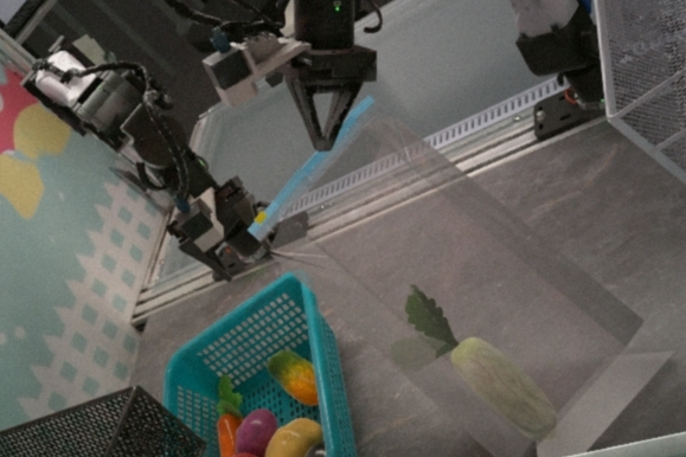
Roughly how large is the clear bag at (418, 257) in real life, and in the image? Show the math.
Actual size ≈ 38.6 cm
Edge pixels: (308, 162), (611, 424)
Size in pixels = √((611 − 308)² + (424 − 162)²) = 401 px
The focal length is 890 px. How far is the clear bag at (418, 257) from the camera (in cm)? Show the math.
Depth = focal length × actual size / size in pixels = 890 × 38.6 / 401 = 85.7 cm
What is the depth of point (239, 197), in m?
1.062
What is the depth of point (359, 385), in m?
1.138
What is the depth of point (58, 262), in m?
1.540
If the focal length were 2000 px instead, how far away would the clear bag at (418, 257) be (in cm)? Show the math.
Depth = focal length × actual size / size in pixels = 2000 × 38.6 / 401 = 192.5 cm
